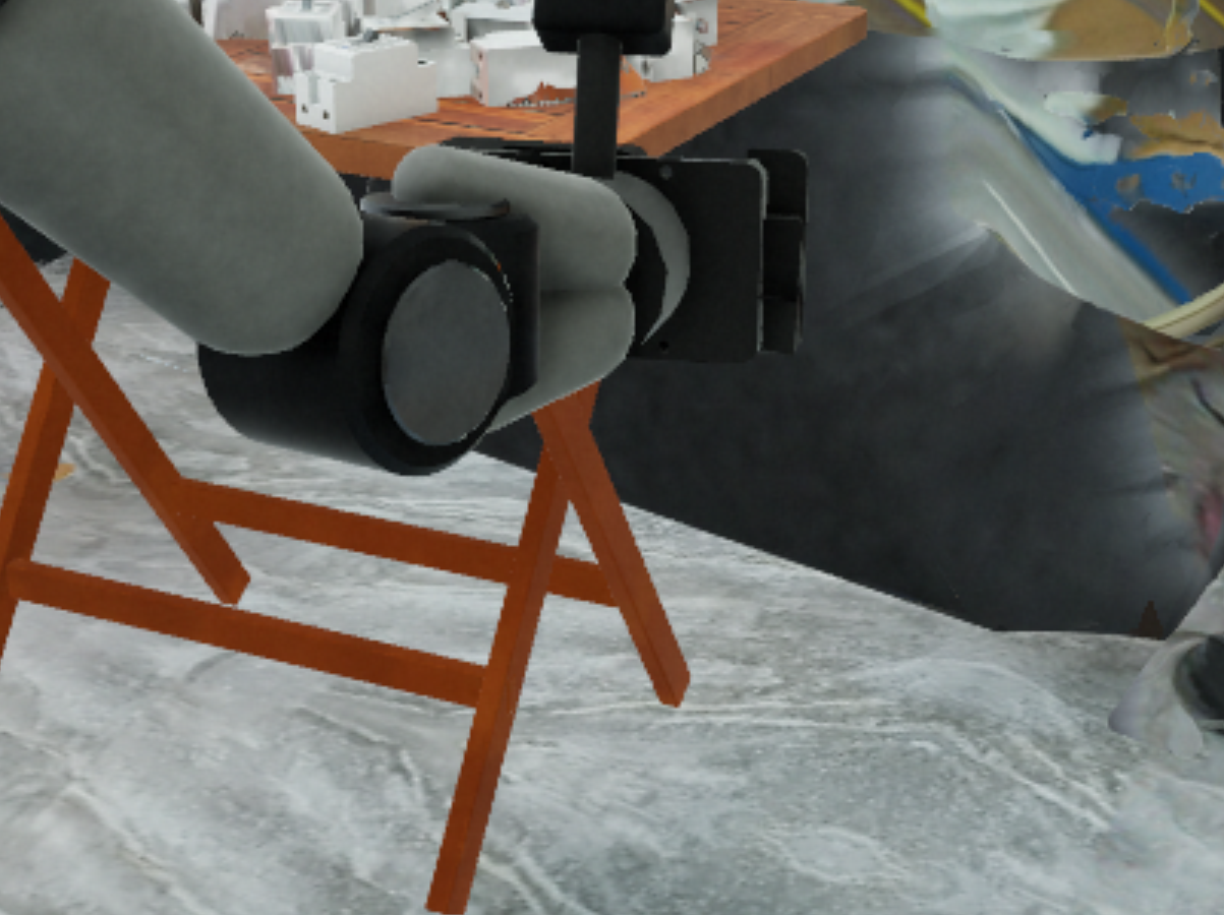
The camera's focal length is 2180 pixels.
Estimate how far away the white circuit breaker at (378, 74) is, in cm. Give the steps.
Actual size ≈ 7.5 cm
Edge pixels: (296, 93), (432, 63)
Apparent size = √((432 − 296)² + (93 − 63)²) = 139 px
Depth = focal length × actual size ÷ apparent size = 2180 × 7.5 ÷ 139 = 117.6 cm
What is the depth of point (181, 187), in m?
0.471
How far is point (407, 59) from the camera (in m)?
1.155
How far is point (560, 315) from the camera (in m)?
0.636
